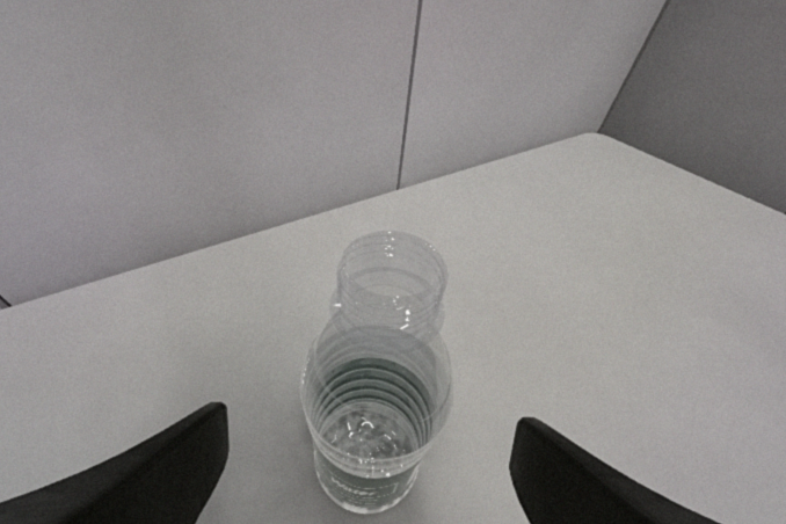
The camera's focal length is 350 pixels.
The straight-line distance between the gripper tips and the point at (688, 402) is 0.273 meters.
Depth-wise, along the approach, the point at (706, 434) lies in front of the fingers by 0.110 meters.
In the left-right direction, the point at (706, 434) is displaced from the claw by 0.230 meters to the right.
In the eye-in-hand camera, the up/down gap between the gripper's aim and the point at (706, 434) is 0.079 meters down.
The lateral correction needed for the point at (587, 297) is to the right.
